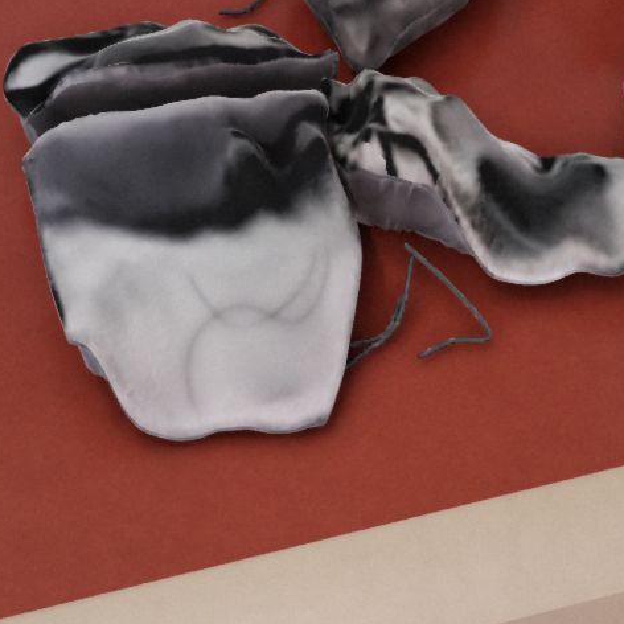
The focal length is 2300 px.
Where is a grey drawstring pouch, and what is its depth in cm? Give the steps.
Position in the image: (192, 323)
Edges: (169, 103), (242, 429)
Size in pixels = √((242 − 169)² + (429 − 103)²) = 334 px
Physical size ≈ 13.5 cm
Distance = focal length × physical size ÷ size in pixels = 2300 × 13.5 ÷ 334 = 93.0 cm
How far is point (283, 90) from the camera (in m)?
0.987
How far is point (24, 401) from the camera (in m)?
0.940
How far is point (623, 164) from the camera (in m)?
0.970
